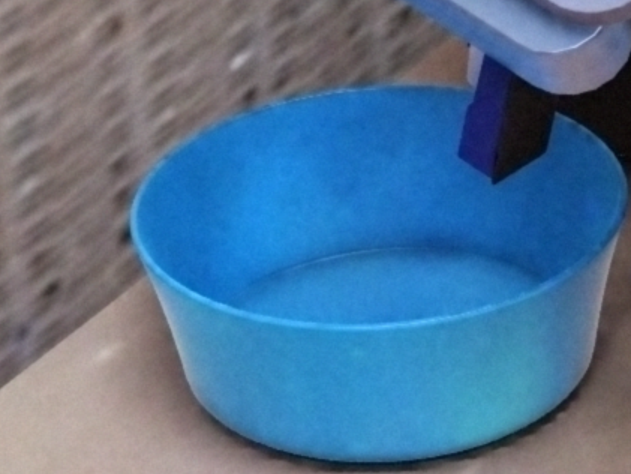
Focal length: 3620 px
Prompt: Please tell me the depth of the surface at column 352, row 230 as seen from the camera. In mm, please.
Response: roughly 919 mm

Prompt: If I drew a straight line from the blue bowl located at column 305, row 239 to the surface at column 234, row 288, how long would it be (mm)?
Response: roughly 24 mm

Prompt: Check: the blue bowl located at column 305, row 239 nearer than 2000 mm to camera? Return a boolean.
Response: true

